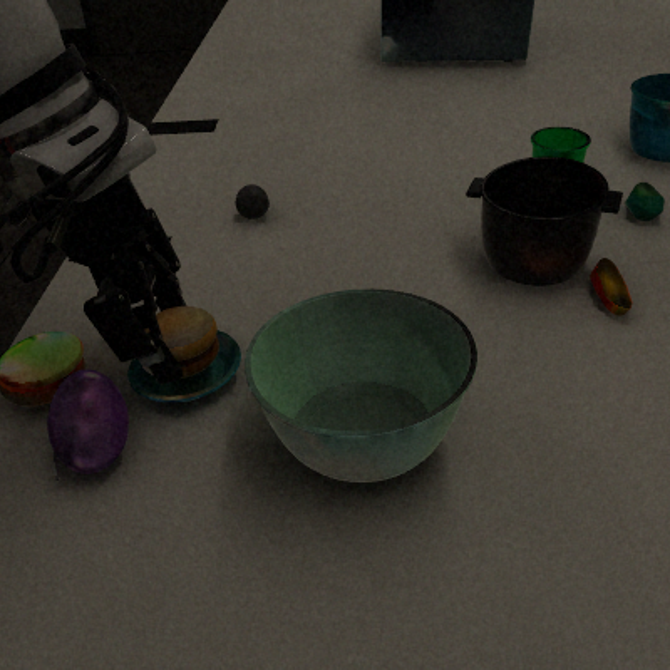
narrower than 10 cm, the purple toy vegetable @ (76, 441)? (Y/N) -> Y
From this photo, how wide is the pale green bowl @ (359, 416)? Answer in a sentence. -> The pale green bowl @ (359, 416) is approximately 16.0 cm in width.
What would you say the width of the black cooking pot @ (535, 228) is? Answer in a sentence. -> The physical width of the black cooking pot @ (535, 228) comes out to 13.0 cm.
